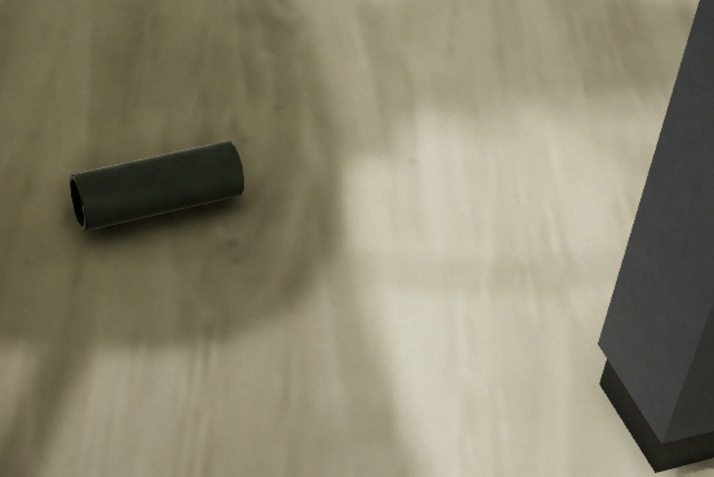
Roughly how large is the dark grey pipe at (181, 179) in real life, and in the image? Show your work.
True size ≈ 6.3 cm
Edge pixels: (72, 204), (242, 166)
Size in pixels = √((242 − 72)² + (204 − 166)²) = 174 px
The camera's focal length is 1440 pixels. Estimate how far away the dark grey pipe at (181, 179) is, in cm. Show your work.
Depth = focal length × true size ÷ size in pixels = 1440 × 6.3 ÷ 174 = 52.1 cm
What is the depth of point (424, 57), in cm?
61.1
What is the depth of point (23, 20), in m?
0.613
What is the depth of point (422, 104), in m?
0.587
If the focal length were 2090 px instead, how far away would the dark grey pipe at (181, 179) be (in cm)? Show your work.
Depth = focal length × true size ÷ size in pixels = 2090 × 6.3 ÷ 174 = 75.7 cm
